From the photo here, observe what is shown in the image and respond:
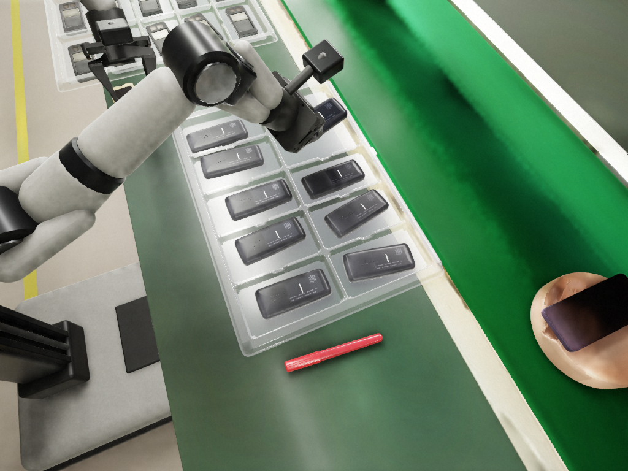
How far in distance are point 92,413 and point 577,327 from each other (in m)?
1.08

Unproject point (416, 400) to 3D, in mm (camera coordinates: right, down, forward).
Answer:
(137, 221, 481)

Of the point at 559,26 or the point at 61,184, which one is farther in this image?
the point at 559,26

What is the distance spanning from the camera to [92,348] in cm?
100.1

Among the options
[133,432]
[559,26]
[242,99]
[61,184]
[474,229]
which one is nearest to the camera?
[61,184]

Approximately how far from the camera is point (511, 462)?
1.483ft

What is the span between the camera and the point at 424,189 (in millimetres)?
646

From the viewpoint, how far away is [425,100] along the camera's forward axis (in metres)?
0.75

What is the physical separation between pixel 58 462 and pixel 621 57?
167.0 centimetres

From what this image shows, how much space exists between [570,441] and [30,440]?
1.15m

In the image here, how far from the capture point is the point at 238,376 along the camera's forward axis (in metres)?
0.49

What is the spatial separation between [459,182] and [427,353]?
0.32m

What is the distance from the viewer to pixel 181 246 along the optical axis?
1.881ft

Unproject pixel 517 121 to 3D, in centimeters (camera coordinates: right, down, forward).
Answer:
(41.6, -23.3, 73.2)

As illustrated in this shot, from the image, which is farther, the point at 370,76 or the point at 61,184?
the point at 370,76

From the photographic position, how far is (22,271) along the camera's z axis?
1.205 feet

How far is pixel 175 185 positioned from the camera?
0.63 meters
